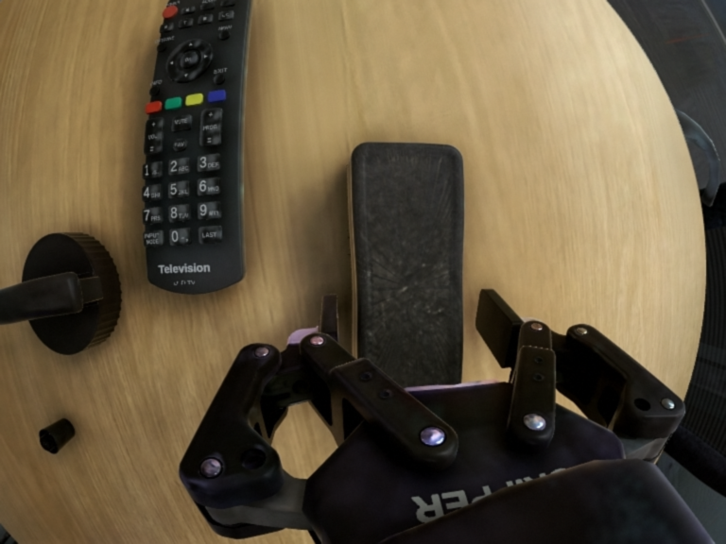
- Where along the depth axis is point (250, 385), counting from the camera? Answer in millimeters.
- It's about 94 mm away.
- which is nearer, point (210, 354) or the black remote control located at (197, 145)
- The black remote control located at (197, 145) is closest.
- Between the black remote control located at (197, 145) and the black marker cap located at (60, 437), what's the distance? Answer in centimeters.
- Roughly 20.2 cm in a straight line.
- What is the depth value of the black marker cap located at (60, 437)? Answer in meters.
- The depth is 0.151 m.
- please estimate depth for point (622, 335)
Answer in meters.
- Looks like 0.191 m.
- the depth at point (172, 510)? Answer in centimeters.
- It's roughly 17.8 cm from the lens.
